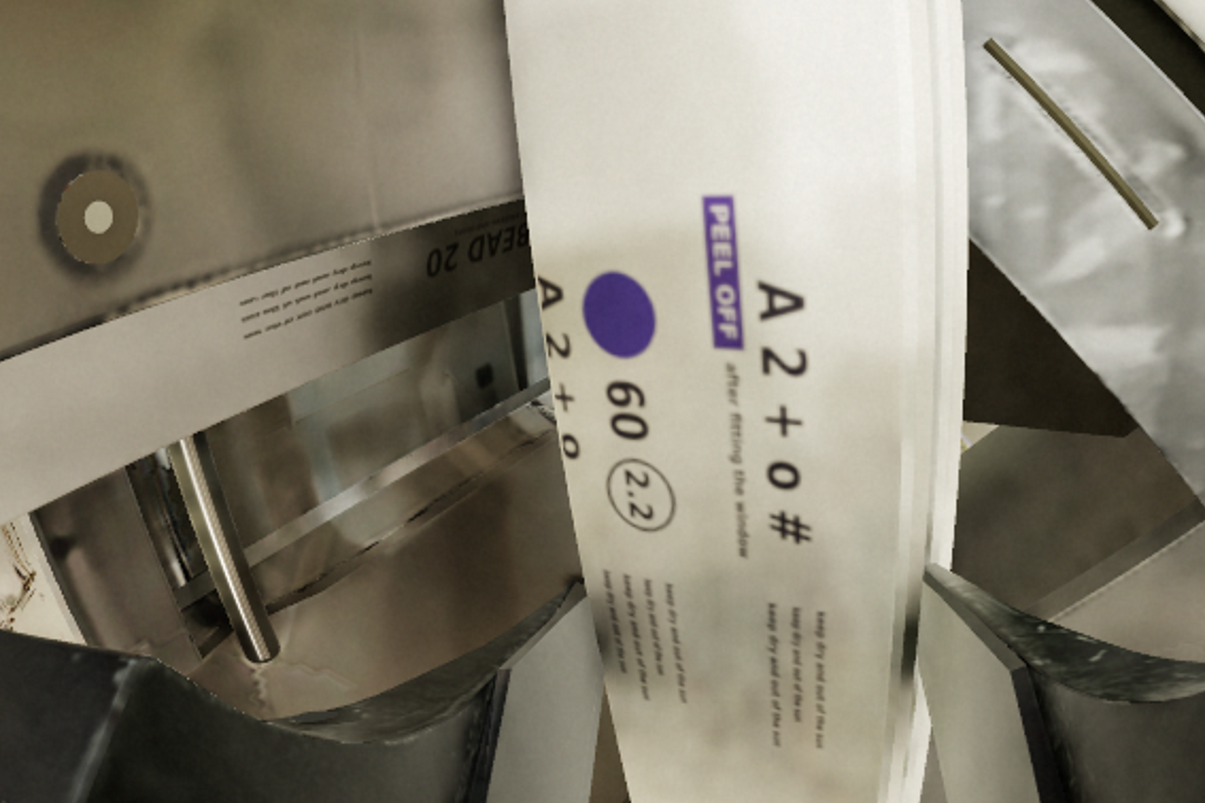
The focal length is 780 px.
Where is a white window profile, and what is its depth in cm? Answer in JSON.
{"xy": [713, 319], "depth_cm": 10.5}
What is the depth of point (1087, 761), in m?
0.06
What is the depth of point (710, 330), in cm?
10.6
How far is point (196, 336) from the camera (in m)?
0.18
